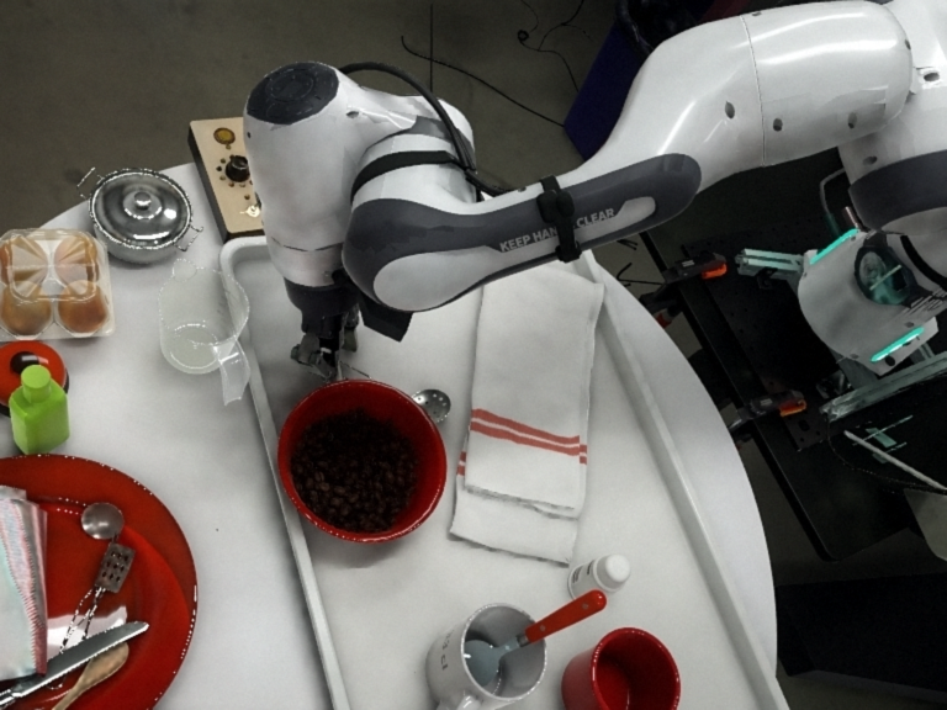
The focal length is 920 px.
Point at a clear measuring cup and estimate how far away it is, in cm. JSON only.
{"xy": [217, 314], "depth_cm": 92.3}
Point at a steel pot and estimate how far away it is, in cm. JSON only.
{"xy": [141, 253], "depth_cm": 92.0}
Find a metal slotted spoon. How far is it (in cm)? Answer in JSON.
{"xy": [419, 402], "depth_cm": 97.2}
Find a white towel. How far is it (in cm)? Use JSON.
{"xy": [548, 402], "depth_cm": 102.0}
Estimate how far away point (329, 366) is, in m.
0.89
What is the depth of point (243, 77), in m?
2.06
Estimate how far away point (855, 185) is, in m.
0.72
